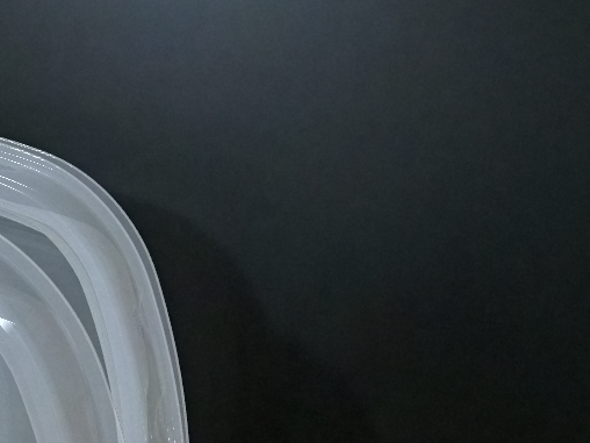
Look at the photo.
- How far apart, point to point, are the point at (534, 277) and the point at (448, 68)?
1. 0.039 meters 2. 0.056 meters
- 2
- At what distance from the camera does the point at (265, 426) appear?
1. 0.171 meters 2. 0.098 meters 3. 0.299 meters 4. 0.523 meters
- 3
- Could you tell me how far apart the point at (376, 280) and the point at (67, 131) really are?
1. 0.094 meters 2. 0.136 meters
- 1
